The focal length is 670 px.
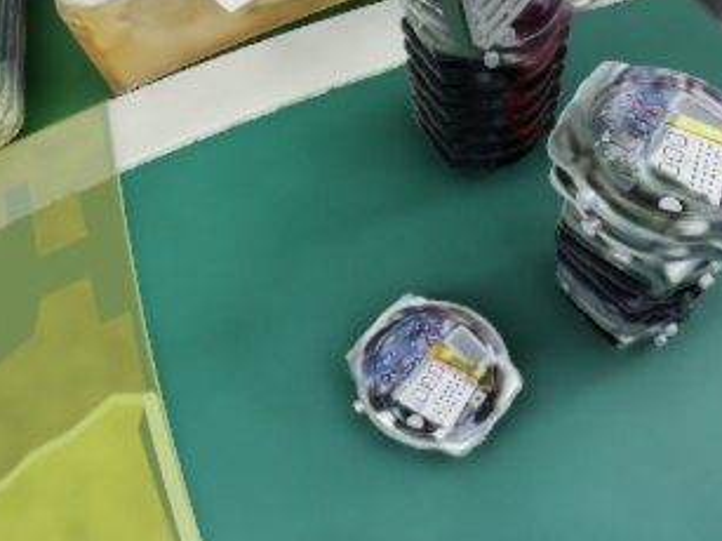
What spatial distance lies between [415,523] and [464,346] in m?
0.053

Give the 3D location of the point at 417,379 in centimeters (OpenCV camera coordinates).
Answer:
(1.6, 3.1, 18.9)

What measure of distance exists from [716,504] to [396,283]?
0.399 feet

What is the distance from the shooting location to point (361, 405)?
0.621ft

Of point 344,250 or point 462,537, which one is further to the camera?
point 344,250

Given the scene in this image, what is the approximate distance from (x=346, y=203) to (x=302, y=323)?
0.153ft

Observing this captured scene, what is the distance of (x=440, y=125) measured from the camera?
21.1 cm

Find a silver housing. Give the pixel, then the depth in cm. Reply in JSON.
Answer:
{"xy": [438, 401], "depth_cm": 18.5}

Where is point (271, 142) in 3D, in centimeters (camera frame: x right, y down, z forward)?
(-3.4, -4.8, 24.9)

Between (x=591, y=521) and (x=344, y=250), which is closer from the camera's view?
(x=591, y=521)

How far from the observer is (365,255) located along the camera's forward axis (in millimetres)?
222

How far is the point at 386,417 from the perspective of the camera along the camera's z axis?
185 mm

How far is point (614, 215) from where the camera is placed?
12.4 cm

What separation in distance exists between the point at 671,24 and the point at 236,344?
226mm

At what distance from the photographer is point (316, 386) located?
0.202 m

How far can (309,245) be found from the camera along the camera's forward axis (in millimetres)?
226

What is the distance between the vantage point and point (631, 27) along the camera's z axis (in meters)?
0.263
